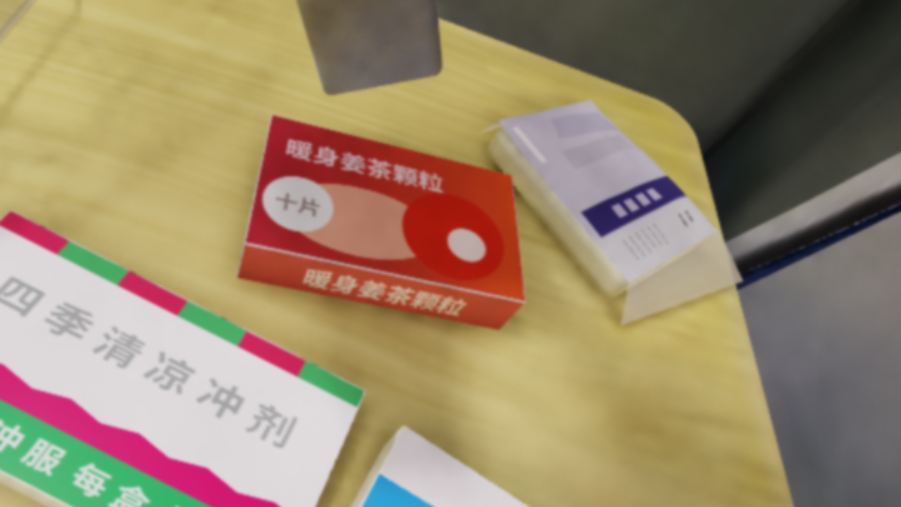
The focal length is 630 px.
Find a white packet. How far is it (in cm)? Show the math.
Pixel: (544, 162)
Opposite edges: (540, 111), (688, 300)
Span in the image = sqrt((688 - 540)^2 + (300 - 111)^2) = 240 px
True span: about 11.4 cm
Depth = focal length * true span / span in the image = 630 * 11.4 / 240 = 29.9 cm
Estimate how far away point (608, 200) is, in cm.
29.0
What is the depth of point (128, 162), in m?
0.253
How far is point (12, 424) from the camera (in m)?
0.174
